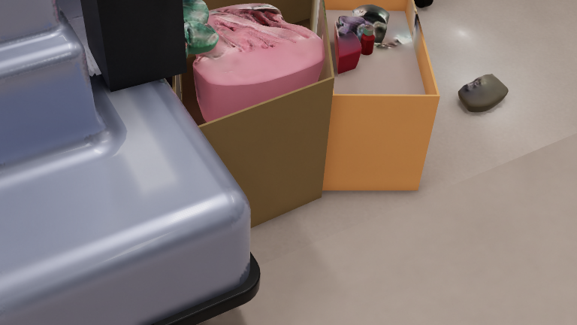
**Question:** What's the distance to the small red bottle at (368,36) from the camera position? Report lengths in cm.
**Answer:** I'd say 165 cm.

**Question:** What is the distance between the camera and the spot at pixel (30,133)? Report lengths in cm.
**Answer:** Approximately 117 cm.

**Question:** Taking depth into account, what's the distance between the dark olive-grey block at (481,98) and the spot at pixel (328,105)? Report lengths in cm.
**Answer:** About 55 cm apart.

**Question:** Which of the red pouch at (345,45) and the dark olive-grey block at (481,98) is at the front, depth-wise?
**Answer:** The red pouch is nearer.

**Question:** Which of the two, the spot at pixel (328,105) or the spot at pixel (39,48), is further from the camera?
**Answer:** The spot at pixel (328,105).

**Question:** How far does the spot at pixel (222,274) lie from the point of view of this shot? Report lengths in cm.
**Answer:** Somewhere near 126 cm.

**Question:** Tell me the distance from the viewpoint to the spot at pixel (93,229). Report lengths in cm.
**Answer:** 113 cm.

